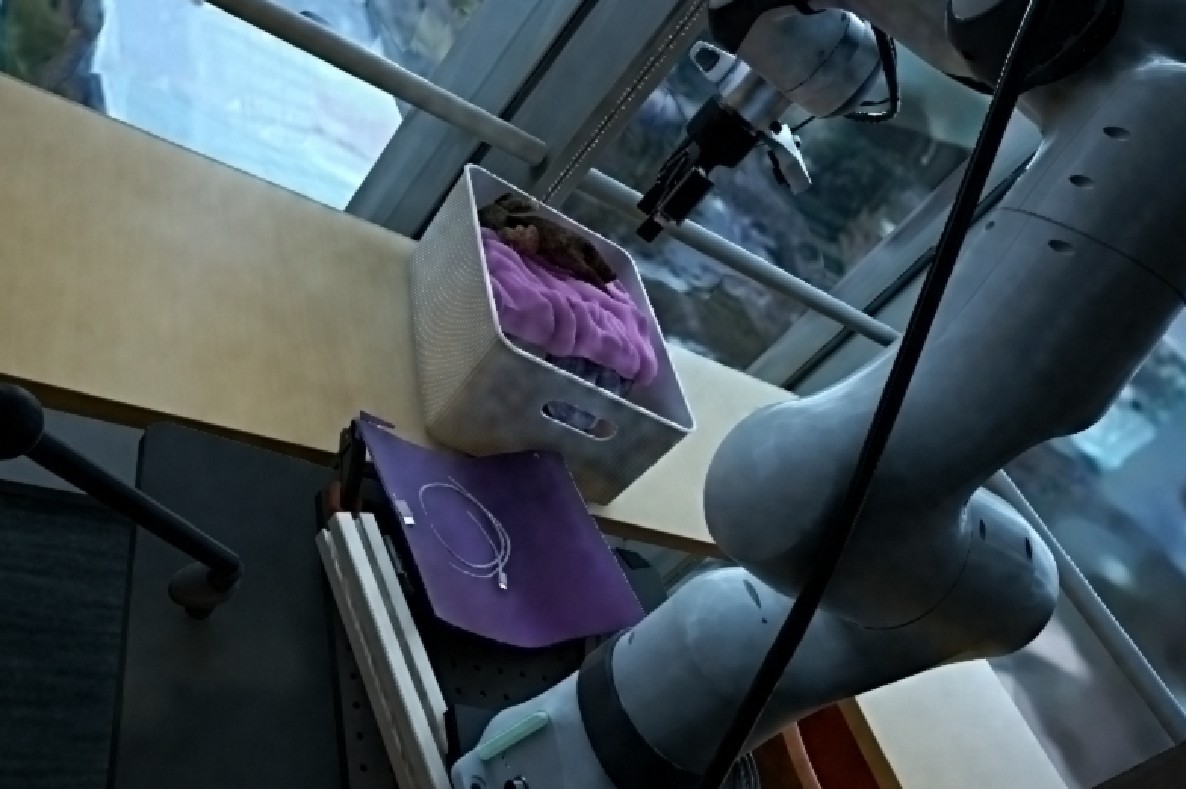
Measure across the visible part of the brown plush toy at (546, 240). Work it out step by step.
Actual size ≈ 18.0 cm
Opposite edges: (493, 203), (607, 283)
Size in pixels = √((607 - 493)² + (283 - 203)²) = 139 px
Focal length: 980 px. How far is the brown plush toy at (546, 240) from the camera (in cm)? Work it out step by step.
Distance = focal length × actual size / size in pixels = 980 × 18.0 / 139 = 126.9 cm
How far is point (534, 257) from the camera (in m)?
1.271
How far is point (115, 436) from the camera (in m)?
1.772
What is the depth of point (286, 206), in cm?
123.5
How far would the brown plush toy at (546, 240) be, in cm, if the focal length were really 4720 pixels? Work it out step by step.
Distance = focal length × actual size / size in pixels = 4720 × 18.0 / 139 = 611.2 cm
